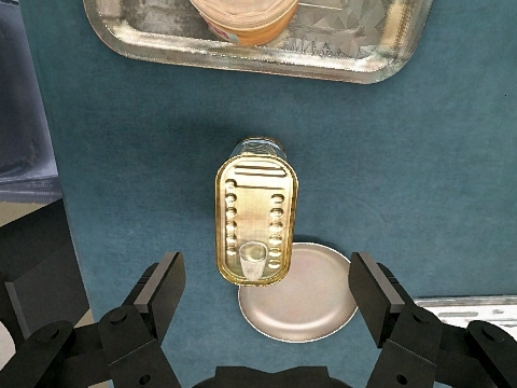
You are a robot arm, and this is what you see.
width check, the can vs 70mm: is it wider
No.
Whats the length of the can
About 123mm.
